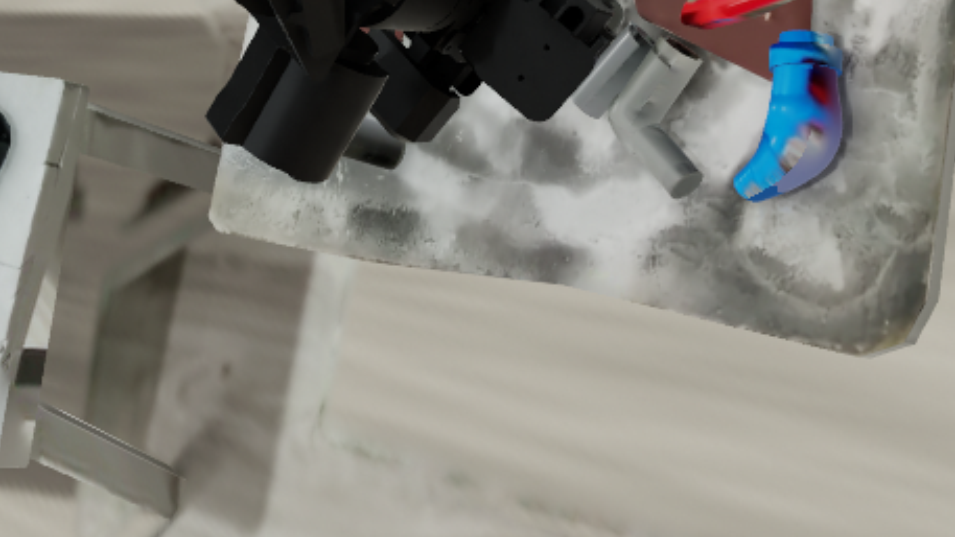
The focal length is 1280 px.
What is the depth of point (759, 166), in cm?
66.1
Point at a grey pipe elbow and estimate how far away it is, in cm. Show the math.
Pixel: (648, 103)
Endpoints: (654, 44), (656, 179)
Size in the image = √((656 − 654)² + (179 − 44)²) = 135 px
Physical size ≈ 7.6 cm
Distance = focal length × physical size / size in the image = 1280 × 7.6 / 135 = 72.1 cm
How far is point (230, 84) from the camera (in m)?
0.574
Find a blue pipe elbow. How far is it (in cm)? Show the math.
Pixel: (770, 174)
Endpoints: (778, 194), (821, 33)
Size in the image = √((821 − 778)² + (194 − 33)²) = 167 px
Physical size ≈ 8.6 cm
Distance = focal length × physical size / size in the image = 1280 × 8.6 / 167 = 65.9 cm
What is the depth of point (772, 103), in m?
0.662
